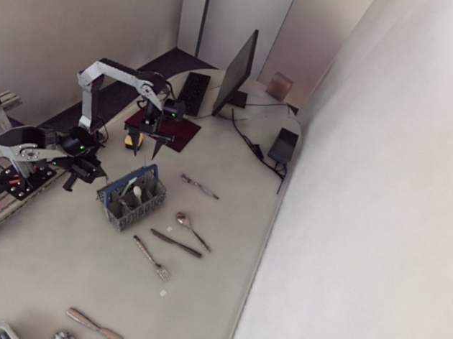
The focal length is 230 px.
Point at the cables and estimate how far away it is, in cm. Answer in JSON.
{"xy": [261, 157], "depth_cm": 129.9}
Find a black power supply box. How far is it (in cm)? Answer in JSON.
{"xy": [289, 141], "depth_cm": 138.2}
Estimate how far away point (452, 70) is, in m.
0.458
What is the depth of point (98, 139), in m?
1.103
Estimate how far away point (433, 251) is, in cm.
29.5
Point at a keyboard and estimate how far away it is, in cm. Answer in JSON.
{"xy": [198, 81], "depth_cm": 160.4}
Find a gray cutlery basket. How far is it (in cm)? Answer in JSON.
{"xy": [129, 197], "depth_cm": 90.9}
